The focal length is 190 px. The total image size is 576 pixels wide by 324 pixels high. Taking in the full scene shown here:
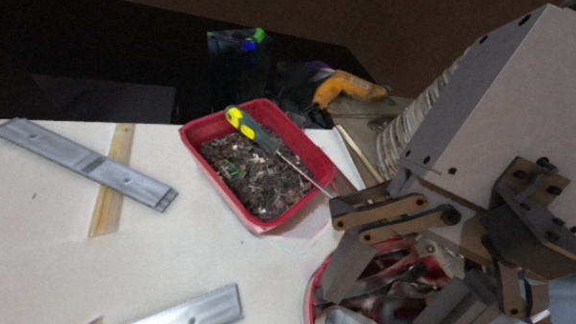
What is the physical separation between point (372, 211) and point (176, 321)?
0.225 meters

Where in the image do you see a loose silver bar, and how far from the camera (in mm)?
[149, 192], 249 mm

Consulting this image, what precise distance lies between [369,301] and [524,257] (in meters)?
0.178

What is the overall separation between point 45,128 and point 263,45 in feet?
1.937

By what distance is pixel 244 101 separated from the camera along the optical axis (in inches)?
30.22

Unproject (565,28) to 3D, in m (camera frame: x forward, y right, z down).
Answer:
(0.086, 0.124, -0.060)

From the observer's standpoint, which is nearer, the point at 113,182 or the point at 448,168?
the point at 448,168

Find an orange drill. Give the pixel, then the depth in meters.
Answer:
[356,91], 0.521 meters

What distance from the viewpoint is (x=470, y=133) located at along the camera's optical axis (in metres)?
0.100

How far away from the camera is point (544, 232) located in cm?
8.0

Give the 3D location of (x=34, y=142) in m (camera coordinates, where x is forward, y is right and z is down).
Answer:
(0.245, -0.343, -0.027)

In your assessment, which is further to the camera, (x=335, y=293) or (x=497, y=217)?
(x=335, y=293)

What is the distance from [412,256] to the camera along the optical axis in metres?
0.237

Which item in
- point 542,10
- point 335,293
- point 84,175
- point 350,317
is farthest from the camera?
point 84,175

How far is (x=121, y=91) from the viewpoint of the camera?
67.4 cm

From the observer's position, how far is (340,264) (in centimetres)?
13.9

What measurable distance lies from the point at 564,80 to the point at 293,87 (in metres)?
0.825

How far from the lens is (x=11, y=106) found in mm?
346

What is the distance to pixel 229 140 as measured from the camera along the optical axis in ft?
1.006
